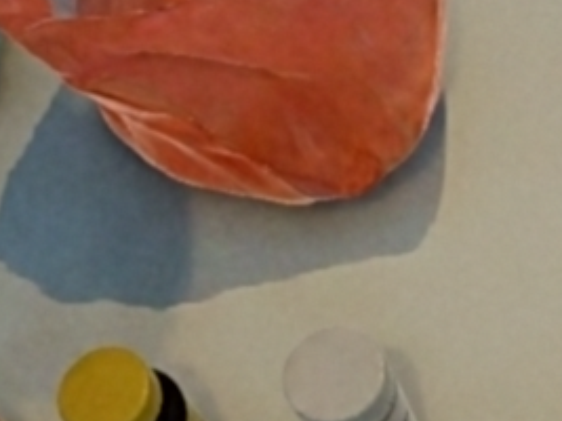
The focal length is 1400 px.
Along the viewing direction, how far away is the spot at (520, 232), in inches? 27.0 inches
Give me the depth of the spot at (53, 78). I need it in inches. 32.4 inches
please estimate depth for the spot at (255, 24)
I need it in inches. 24.4 inches
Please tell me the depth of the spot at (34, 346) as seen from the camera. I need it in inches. 28.6 inches
